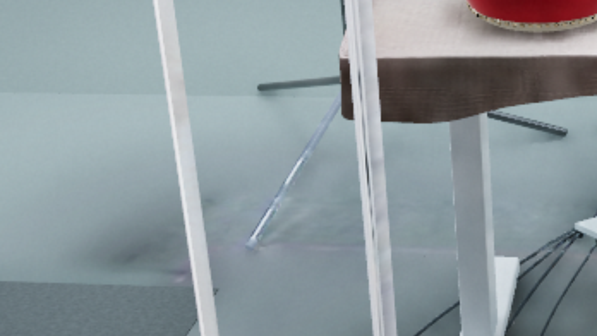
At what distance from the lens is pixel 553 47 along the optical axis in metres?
2.036

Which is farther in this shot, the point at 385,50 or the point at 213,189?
the point at 213,189

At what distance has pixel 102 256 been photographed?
119.72 inches

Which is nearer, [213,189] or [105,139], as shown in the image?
[213,189]

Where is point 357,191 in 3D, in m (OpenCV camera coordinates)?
(0.122, 0.048, 3.180)

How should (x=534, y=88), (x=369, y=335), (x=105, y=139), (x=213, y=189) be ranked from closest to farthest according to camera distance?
(x=534, y=88) < (x=369, y=335) < (x=213, y=189) < (x=105, y=139)

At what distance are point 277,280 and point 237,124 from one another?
2.362 ft

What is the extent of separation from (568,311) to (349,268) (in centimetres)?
43.6

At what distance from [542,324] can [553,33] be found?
744 mm

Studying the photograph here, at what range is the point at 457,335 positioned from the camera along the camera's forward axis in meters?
2.663

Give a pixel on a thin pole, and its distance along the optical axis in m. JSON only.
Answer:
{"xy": [258, 235], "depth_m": 3.002}

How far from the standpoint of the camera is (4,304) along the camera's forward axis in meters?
2.908

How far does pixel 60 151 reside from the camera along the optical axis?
11.461 ft

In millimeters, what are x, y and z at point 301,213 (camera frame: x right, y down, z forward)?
(6, 91, 3117)

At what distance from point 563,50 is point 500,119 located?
1266 mm

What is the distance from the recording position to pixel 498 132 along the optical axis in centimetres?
336.1

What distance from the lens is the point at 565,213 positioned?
300.8cm

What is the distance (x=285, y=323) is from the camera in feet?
9.037
